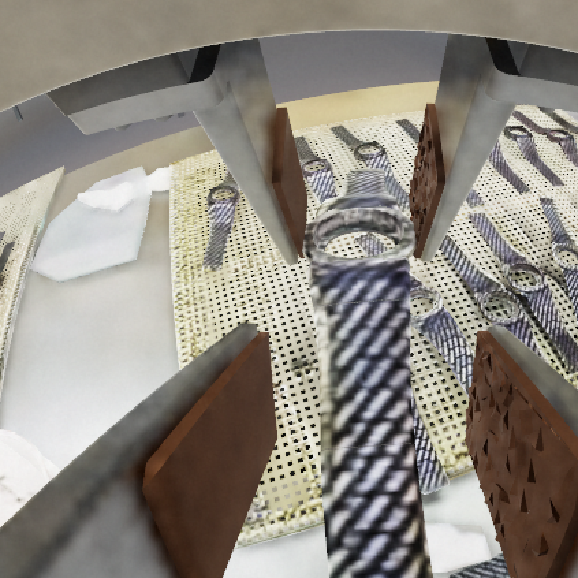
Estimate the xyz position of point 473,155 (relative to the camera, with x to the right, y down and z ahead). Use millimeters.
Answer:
(36, -28, 76)

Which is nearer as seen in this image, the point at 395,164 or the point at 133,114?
the point at 133,114

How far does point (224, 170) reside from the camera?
0.531 metres

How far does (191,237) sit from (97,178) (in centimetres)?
28.2

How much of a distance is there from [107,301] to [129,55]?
1.312ft

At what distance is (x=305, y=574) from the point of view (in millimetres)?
217

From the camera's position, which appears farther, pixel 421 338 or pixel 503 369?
pixel 421 338

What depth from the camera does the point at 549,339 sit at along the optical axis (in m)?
0.286

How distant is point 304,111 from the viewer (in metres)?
0.618

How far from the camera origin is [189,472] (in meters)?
0.043

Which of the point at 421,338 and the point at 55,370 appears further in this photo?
the point at 55,370

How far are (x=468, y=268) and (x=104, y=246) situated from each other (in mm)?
397

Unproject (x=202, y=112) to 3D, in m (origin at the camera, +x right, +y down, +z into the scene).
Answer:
(-0.016, -0.032, 0.070)

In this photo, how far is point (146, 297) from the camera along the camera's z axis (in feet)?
1.311

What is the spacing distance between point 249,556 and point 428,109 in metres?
0.262

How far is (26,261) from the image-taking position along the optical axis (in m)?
0.479

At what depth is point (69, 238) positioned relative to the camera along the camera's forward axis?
0.497 m
